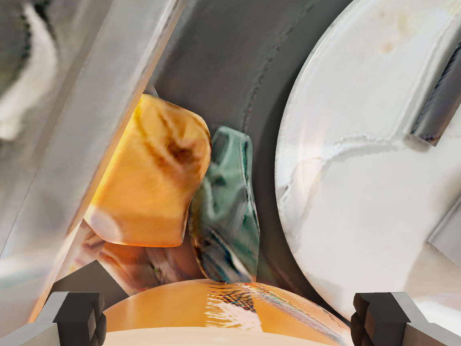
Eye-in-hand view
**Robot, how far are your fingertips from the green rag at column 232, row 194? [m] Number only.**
0.153

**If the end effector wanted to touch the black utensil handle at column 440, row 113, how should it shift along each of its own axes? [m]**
right 0.139, up 0.032 and forward 0.159

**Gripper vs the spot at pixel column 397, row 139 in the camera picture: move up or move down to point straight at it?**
up

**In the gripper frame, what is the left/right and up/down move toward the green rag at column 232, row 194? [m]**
right 0.008 and down 0.019

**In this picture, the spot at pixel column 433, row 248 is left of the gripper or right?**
right

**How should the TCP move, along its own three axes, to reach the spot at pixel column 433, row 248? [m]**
right 0.149, down 0.061 and forward 0.156

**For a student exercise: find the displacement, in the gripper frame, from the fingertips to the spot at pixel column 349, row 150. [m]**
right 0.086, up 0.007 and forward 0.164

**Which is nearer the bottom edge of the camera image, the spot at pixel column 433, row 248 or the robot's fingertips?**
the robot's fingertips

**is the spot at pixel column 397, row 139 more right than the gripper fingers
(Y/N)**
Y

